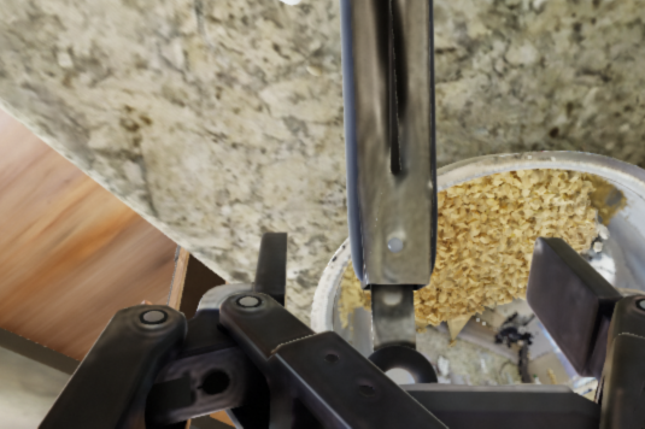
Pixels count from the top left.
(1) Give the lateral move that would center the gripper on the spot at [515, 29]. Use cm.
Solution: 9.1 cm to the right
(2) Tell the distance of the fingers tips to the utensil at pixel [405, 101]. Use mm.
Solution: 47 mm
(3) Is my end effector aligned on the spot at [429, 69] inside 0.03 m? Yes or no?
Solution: No
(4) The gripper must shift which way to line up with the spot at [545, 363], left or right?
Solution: Right
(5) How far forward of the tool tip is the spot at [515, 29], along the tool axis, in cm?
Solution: 18.0 cm
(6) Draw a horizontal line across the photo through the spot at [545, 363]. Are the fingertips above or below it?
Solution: Above
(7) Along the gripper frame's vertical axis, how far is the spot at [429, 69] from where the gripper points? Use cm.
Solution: 4.9 cm up
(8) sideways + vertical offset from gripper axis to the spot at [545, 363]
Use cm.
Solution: 15.2 cm to the right and 19.4 cm down
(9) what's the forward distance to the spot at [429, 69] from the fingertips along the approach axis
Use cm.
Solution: 3.3 cm
